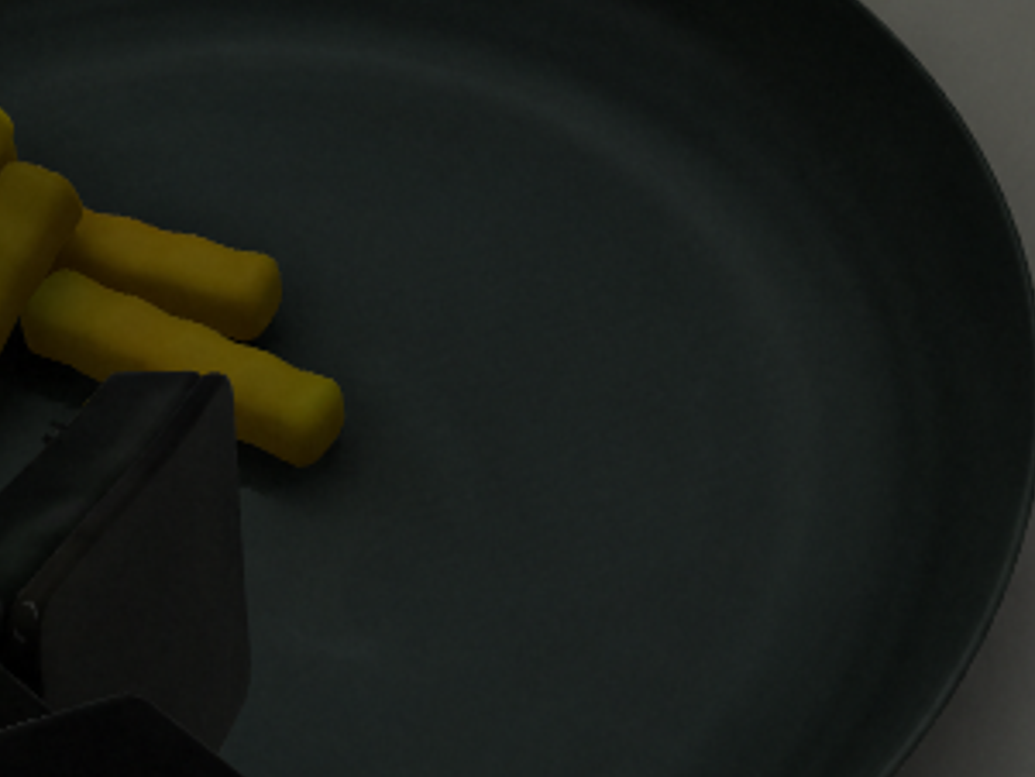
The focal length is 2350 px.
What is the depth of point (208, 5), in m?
0.435
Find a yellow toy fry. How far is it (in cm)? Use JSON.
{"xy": [118, 335], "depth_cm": 36.7}
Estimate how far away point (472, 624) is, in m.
0.352
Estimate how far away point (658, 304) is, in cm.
39.9
